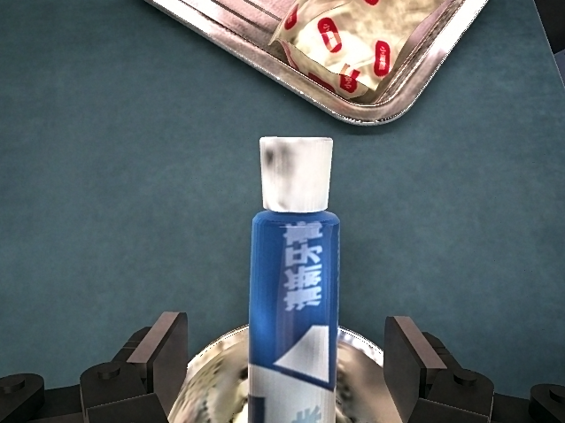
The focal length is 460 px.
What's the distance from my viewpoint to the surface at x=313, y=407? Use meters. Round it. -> Approximately 0.18 meters
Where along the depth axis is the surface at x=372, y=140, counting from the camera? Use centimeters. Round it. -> Approximately 29 centimeters
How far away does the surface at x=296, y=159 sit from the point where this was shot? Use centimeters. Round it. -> Approximately 17 centimeters
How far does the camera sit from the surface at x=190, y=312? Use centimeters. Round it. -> Approximately 25 centimeters
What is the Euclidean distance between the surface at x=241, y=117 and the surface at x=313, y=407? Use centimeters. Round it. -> Approximately 18 centimeters
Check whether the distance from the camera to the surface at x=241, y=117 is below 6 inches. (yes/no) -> No
